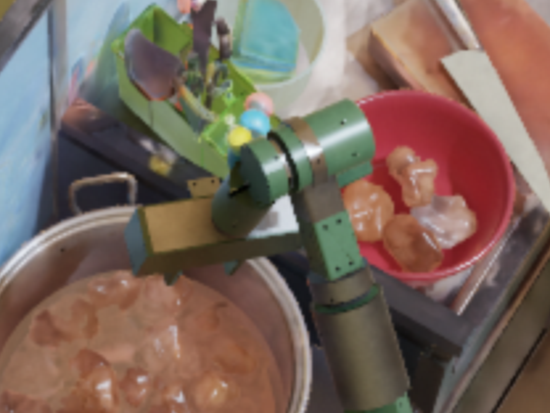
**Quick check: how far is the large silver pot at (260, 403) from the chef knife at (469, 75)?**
41 centimeters

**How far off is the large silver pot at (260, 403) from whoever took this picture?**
268 centimeters

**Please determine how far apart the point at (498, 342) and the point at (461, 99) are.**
28 centimeters

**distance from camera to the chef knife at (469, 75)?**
287 centimeters

